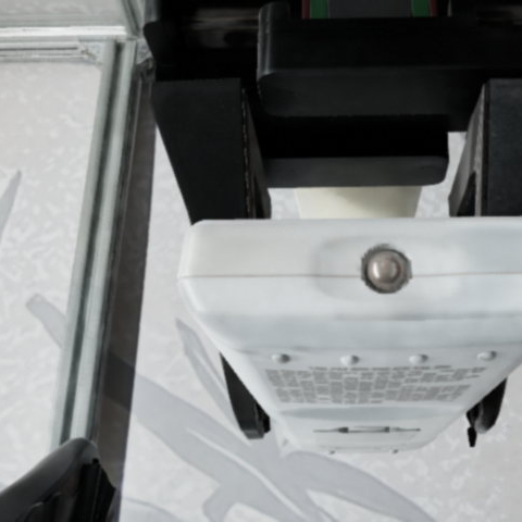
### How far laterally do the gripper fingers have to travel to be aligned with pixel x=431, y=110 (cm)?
1.3cm to the right or so.

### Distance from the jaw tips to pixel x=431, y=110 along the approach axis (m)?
Estimated 0.117m.

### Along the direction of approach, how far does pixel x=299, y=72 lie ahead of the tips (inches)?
Looks like 4.1in.

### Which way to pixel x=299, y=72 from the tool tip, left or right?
For pixel x=299, y=72, it's left.

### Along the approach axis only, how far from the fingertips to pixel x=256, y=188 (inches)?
About 4.5in, forward only.

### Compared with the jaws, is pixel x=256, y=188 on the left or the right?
Easy: left.

